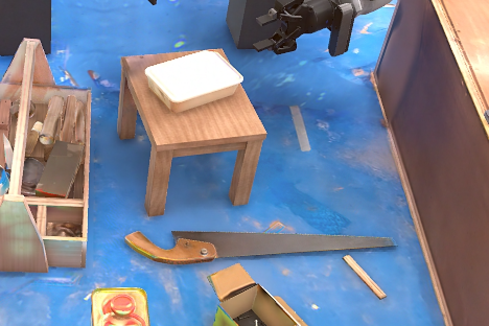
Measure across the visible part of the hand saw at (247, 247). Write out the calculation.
Real size ≈ 52.1 cm
Edge pixels: (130, 247), (379, 247)
Size in pixels = 379 − 130 = 249 px
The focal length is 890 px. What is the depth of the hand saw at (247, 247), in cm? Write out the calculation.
Depth = focal length × real size / size in pixels = 890 × 52.1 / 249 = 186.2 cm
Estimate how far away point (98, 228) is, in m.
1.827
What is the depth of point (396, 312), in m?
1.749
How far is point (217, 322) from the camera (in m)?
1.617
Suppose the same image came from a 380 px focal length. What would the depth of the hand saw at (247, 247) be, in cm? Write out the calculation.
Depth = focal length × real size / size in pixels = 380 × 52.1 / 249 = 79.5 cm
